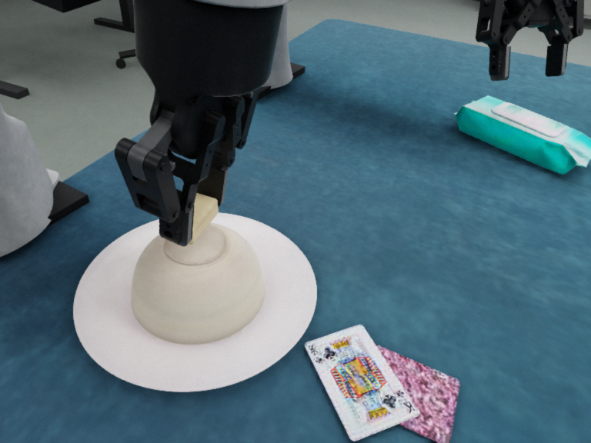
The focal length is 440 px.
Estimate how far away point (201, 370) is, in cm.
32.3
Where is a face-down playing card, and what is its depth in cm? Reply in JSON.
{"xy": [438, 394], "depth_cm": 33.3}
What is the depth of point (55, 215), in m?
0.452
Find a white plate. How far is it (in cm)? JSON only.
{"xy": [101, 338], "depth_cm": 33.5}
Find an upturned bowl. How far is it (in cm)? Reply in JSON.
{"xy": [215, 284], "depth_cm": 33.2}
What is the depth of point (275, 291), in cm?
39.1
